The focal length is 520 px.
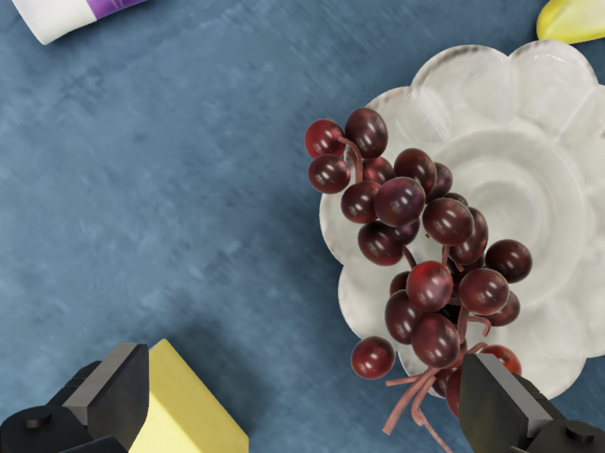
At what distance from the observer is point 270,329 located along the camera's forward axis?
27.5 centimetres

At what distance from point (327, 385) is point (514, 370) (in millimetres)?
97

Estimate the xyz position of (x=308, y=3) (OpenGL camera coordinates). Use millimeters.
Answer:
(3, 119, -280)

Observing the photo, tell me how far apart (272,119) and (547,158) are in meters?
0.138

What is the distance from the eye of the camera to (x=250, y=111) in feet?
0.906

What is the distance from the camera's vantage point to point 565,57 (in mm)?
252

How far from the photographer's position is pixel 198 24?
0.899 feet

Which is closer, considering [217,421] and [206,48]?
[217,421]

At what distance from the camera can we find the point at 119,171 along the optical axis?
269 mm

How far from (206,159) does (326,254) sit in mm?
80

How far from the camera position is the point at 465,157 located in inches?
10.02

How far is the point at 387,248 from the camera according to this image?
0.723 ft

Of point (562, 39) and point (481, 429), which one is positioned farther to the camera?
point (562, 39)

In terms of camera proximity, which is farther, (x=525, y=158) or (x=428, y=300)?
(x=525, y=158)

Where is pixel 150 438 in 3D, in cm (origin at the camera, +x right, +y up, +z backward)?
(-5.8, -8.1, -19.9)

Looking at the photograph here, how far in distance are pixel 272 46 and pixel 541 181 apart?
154mm

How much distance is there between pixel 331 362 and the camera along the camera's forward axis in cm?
27.8
